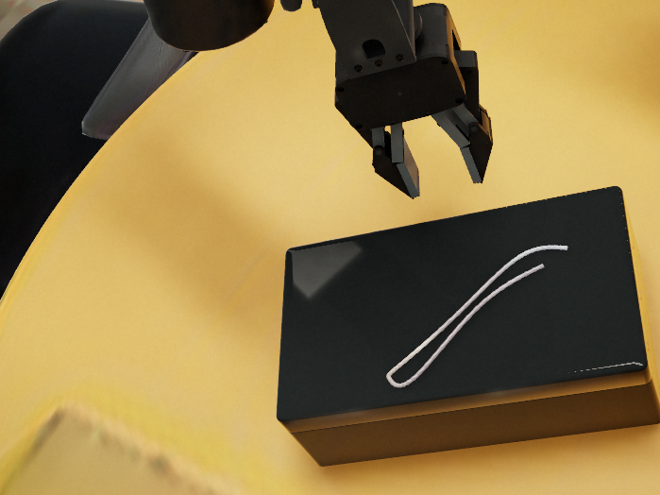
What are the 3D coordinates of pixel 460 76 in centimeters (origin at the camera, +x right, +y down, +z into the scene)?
(8.3, -10.8, 74.0)

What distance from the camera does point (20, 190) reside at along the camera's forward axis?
147.5cm

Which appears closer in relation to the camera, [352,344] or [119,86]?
[352,344]

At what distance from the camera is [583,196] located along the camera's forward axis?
787 millimetres

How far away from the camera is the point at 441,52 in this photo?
72.2 centimetres

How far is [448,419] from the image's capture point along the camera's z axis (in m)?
0.767

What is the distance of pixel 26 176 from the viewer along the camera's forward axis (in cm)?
148.5

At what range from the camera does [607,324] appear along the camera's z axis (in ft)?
2.388

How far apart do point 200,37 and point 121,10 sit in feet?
3.231

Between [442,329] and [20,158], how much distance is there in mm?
899

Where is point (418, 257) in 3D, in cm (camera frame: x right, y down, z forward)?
(6.2, 0.7, 80.8)

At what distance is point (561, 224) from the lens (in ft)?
2.562

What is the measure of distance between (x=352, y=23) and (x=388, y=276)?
0.665 feet

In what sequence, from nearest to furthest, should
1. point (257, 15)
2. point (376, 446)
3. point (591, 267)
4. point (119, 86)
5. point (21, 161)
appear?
point (257, 15), point (591, 267), point (376, 446), point (119, 86), point (21, 161)

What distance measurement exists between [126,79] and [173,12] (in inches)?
20.28

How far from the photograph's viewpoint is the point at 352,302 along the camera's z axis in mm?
806

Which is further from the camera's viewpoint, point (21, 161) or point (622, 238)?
point (21, 161)
